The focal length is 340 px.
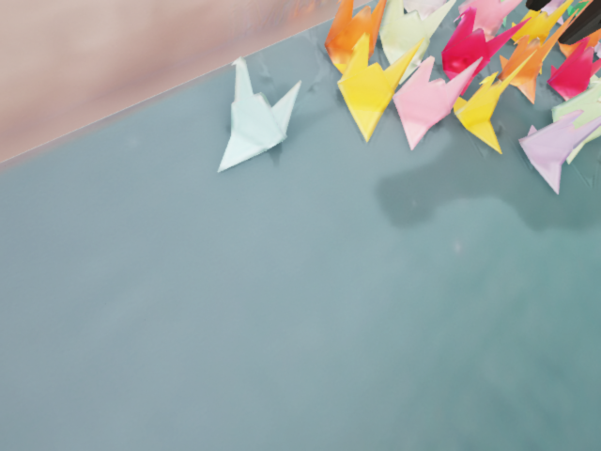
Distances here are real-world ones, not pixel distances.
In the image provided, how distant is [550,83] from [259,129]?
236 millimetres

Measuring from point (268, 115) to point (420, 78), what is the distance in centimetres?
9.8

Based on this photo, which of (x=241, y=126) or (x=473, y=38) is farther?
(x=473, y=38)

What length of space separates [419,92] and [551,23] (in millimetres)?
166

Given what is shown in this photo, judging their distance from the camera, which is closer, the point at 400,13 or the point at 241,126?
the point at 241,126

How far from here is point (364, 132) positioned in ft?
0.70

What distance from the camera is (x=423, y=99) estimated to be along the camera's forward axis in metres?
0.22

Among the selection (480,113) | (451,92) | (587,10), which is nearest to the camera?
(587,10)

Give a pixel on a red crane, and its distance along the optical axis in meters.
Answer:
(577, 69), 0.257 meters

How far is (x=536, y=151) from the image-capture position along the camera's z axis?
229 millimetres

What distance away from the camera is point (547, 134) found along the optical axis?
8.69 inches

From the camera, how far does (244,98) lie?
184mm

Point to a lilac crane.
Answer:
[538,147]

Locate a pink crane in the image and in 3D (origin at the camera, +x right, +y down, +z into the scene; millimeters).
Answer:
(418, 108), at (77, -76, 222)

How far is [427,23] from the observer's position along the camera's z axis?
23.7 centimetres

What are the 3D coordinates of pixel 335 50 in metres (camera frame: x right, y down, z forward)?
(0.024, -0.120, 0.233)

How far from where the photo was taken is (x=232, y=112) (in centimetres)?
19.4

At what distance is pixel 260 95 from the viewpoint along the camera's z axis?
17.5cm

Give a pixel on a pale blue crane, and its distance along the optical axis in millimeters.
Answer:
(254,123), 192 millimeters

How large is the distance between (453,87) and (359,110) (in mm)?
57

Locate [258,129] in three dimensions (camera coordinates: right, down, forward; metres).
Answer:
(-0.024, -0.054, 0.192)

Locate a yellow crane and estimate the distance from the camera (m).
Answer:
[484, 102], 0.227 m
